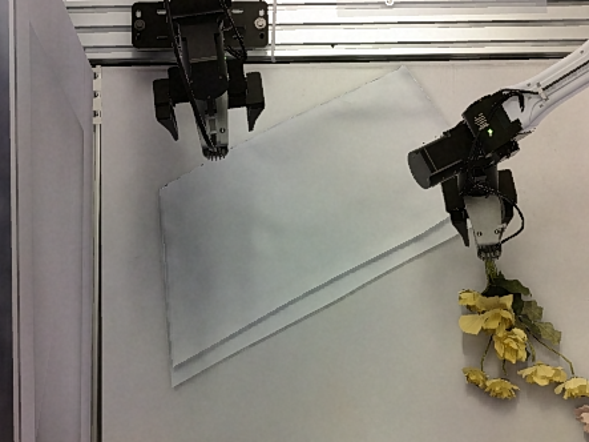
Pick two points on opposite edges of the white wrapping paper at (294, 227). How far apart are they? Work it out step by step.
Actual span ≈ 26.8 cm
Endpoints: (247, 139), (333, 300)
Span in the image = sqrt((333 - 247)^2 + (300 - 139)^2) = 183 px
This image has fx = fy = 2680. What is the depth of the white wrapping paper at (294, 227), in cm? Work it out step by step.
Depth = focal length * actual span / span in the image = 2680 * 26.8 / 183 = 392.5 cm
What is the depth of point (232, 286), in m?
3.886
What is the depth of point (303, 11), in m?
3.940
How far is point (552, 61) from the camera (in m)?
3.945
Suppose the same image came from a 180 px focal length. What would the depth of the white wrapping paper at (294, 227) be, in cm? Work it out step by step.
Depth = focal length * actual span / span in the image = 180 * 26.8 / 183 = 26.4 cm
